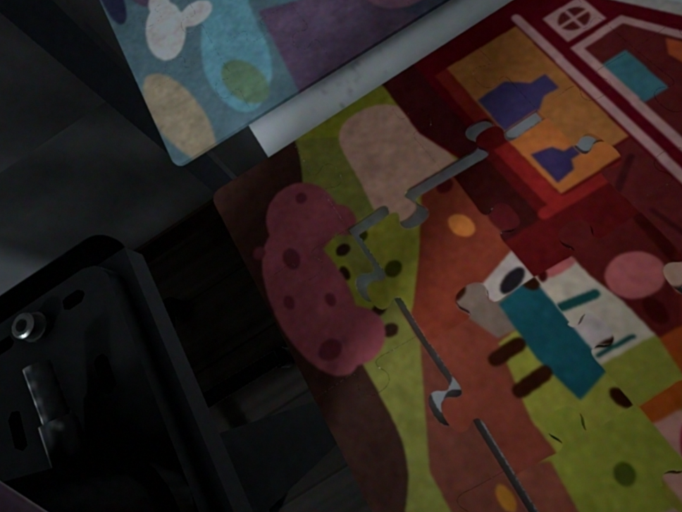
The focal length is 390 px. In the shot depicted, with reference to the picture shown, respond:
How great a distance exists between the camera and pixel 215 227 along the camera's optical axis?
3.397ft

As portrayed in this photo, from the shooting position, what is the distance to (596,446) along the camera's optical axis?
128 millimetres

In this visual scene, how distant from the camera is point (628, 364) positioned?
5.22 inches

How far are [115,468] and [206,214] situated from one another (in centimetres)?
94.1

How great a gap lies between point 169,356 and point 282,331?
45mm

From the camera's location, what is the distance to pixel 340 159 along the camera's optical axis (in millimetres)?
174

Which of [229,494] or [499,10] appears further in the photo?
[499,10]

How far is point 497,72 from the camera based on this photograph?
17.1 centimetres

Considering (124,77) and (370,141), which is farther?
(124,77)

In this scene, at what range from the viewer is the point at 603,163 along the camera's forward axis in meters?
0.15

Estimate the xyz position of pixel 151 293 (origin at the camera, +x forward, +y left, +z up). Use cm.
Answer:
(16.9, 8.3, -1.6)

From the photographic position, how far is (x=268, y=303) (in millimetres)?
163

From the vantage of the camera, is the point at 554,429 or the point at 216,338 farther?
the point at 216,338

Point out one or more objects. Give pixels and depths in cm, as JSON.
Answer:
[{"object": "farm puzzle board", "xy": [490, 71], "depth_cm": 17.2}]

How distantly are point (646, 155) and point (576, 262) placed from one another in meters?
0.05

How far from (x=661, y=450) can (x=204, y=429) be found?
0.15 m

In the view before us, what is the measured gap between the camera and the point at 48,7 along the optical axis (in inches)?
14.23

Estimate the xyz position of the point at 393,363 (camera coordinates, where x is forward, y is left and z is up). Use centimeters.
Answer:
(14.7, -2.0, -4.0)
